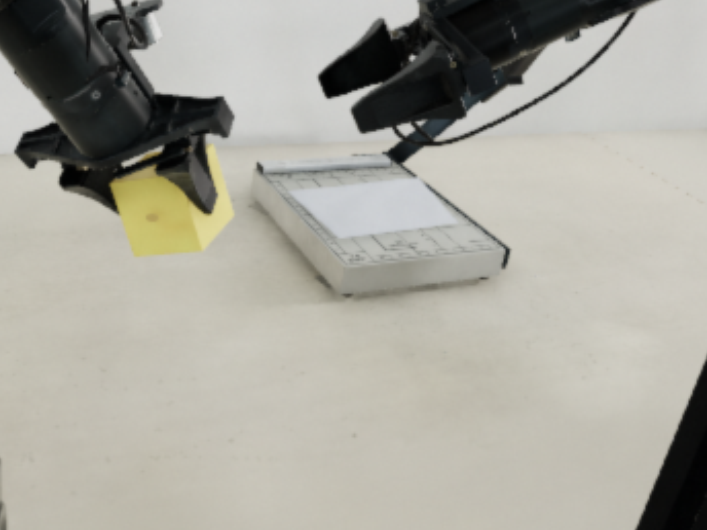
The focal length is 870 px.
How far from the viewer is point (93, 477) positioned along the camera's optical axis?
56.1 cm

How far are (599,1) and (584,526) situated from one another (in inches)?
14.27

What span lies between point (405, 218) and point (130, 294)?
0.292m

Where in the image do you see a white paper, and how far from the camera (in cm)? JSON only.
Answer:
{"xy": [344, 204], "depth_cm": 89.5}

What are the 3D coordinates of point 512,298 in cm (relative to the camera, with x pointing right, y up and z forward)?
(14.8, -3.0, 86.0)

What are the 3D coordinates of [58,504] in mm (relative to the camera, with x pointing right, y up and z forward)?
(-185, -149, 537)

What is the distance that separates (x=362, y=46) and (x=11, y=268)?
36.7 centimetres

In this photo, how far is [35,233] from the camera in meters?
0.814

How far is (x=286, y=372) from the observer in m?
0.695

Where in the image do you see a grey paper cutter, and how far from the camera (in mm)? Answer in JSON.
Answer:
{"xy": [412, 266], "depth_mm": 821}

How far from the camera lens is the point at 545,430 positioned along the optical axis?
69.3 centimetres

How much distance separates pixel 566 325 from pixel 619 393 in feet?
0.317

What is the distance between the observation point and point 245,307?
767mm

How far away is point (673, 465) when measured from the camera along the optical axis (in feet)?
1.134

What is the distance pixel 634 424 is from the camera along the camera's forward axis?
2.362 ft

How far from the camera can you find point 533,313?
2.765 feet
